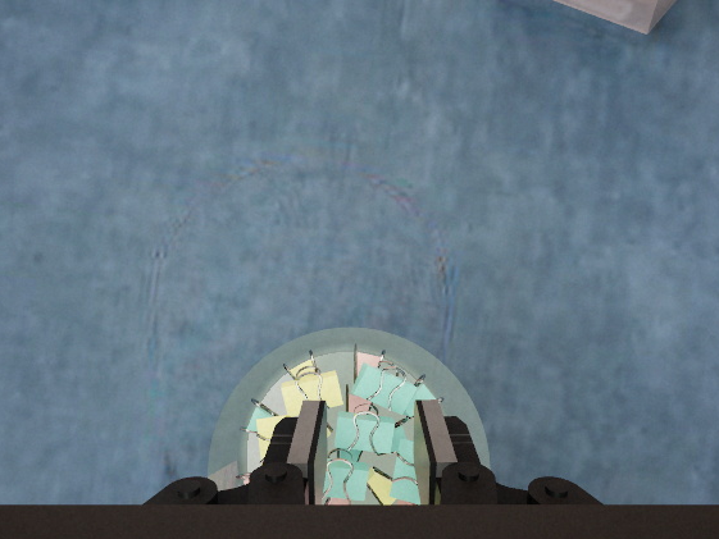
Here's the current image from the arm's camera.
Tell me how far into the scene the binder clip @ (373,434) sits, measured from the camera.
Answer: 22.9 cm
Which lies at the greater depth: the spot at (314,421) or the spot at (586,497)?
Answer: the spot at (314,421)
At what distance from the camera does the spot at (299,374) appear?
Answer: 23.9 cm
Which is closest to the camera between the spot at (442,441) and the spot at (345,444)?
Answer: the spot at (442,441)
